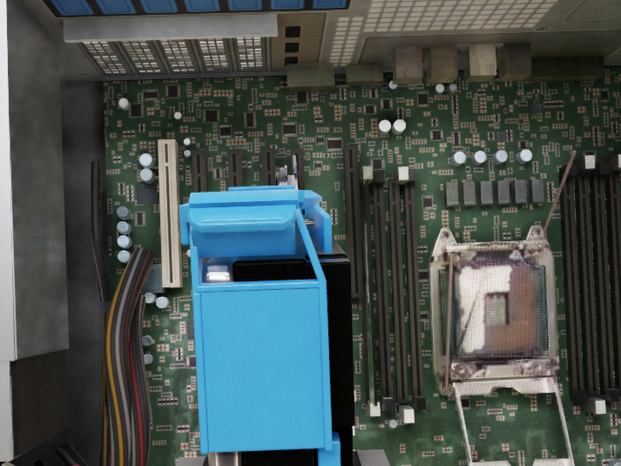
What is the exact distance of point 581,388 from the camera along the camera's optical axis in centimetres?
48.8

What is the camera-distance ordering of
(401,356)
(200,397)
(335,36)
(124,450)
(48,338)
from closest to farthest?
1. (200,397)
2. (48,338)
3. (124,450)
4. (335,36)
5. (401,356)

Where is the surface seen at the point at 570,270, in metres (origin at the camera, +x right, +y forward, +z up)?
(0.158, 0.494, -0.023)

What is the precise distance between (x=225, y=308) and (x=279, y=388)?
0.015 metres

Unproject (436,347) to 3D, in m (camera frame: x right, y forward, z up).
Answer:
(0.076, 0.486, -0.070)

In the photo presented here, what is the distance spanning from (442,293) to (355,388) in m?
0.079

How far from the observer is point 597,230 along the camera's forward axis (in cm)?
49.7

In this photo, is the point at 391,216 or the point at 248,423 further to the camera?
the point at 391,216

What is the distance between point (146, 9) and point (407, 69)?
0.502 feet

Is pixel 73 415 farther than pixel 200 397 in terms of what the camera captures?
Yes

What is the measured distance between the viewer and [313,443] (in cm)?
12.6

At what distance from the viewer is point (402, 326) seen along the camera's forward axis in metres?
0.487

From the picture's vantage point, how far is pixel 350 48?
0.468 meters

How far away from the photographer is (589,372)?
0.489 metres

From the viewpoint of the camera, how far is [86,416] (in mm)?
493

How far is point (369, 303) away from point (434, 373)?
62 millimetres

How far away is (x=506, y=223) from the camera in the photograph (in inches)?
19.78
